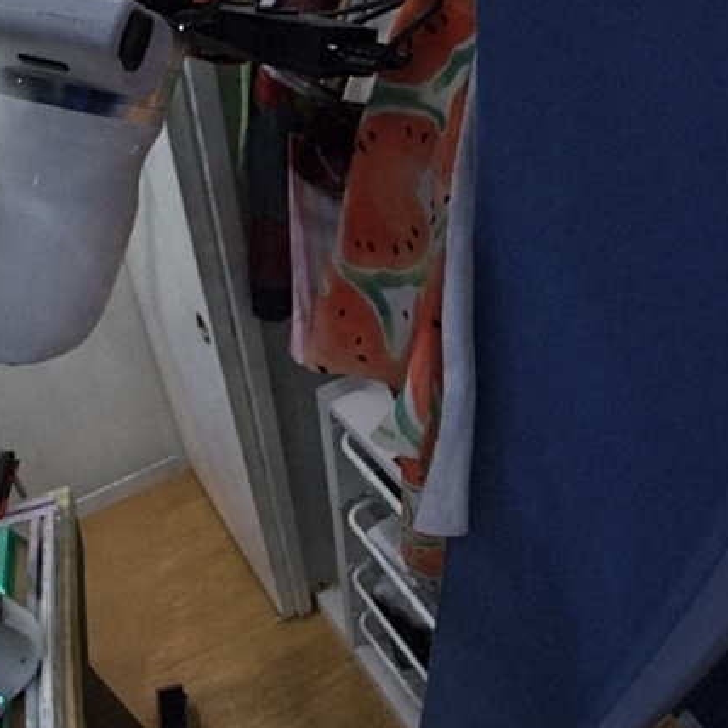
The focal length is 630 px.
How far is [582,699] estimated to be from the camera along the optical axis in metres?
0.269

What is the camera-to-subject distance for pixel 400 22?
25.9 cm

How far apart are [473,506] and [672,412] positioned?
148 mm

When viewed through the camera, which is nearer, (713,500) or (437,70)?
(713,500)

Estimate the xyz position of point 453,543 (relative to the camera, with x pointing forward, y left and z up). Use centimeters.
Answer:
(34.3, -5.2, -10.1)

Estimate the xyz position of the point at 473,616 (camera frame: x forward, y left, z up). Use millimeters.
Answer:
(350, -68, -149)

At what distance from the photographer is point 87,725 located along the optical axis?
0.612 meters

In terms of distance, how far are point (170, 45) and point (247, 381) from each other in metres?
0.906

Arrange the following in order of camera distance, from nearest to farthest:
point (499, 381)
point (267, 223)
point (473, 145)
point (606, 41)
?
point (606, 41), point (473, 145), point (499, 381), point (267, 223)

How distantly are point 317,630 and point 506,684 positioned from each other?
52.66 inches

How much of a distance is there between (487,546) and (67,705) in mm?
572

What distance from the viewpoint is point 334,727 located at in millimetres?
1330

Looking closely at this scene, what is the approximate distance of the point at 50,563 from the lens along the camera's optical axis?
2.319 ft

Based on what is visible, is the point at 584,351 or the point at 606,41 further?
the point at 584,351

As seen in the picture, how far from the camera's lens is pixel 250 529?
1.459m

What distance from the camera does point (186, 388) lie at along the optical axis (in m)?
1.490

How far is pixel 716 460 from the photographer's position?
0.167m
